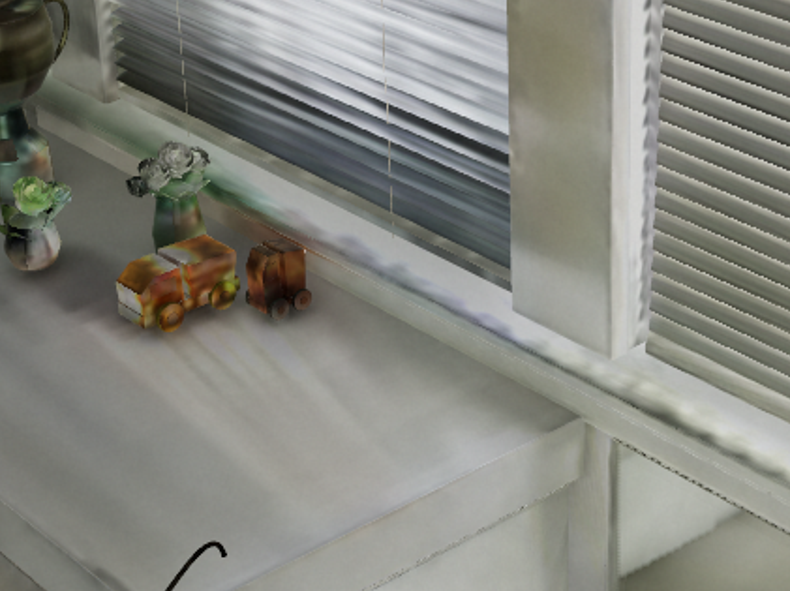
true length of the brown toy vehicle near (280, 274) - 0.08 m.
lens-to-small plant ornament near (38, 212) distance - 2.16 m.
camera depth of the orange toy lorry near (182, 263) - 2.02 m.
